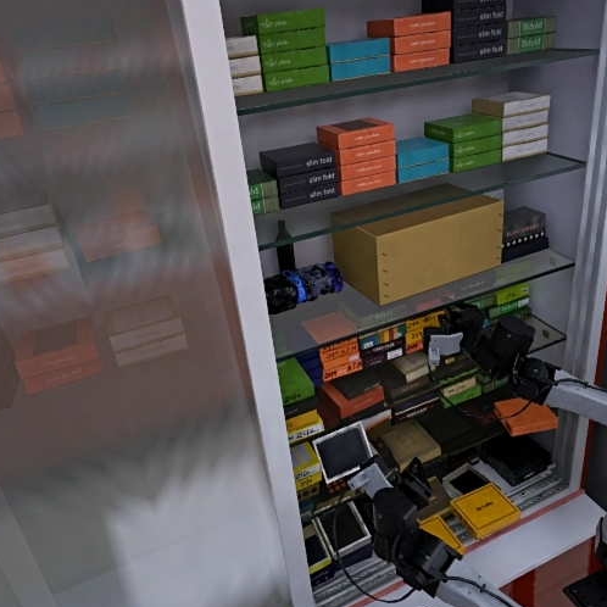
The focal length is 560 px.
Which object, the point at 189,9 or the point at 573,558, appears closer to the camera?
the point at 189,9

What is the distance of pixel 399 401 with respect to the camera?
1.163 meters

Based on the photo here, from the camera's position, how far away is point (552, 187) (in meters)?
1.227

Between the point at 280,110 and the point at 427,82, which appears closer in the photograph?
the point at 427,82

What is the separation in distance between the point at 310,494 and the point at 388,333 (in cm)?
39.4

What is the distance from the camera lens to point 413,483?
3.399 feet

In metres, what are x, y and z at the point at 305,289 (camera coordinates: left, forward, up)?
(-0.004, 1.148, 0.030)

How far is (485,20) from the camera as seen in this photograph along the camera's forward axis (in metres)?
1.028

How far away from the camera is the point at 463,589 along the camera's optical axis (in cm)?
88.1

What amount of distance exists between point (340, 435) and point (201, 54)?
34.10 inches

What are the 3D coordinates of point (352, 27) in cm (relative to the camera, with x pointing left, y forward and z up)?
(-9.9, 110.2, 55.4)

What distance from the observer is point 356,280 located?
1.175 m

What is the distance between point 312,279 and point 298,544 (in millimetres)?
525

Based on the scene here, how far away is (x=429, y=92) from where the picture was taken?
1.215 m

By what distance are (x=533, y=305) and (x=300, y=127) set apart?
0.740m

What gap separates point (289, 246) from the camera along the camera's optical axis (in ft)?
3.921

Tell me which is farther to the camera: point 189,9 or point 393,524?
point 393,524
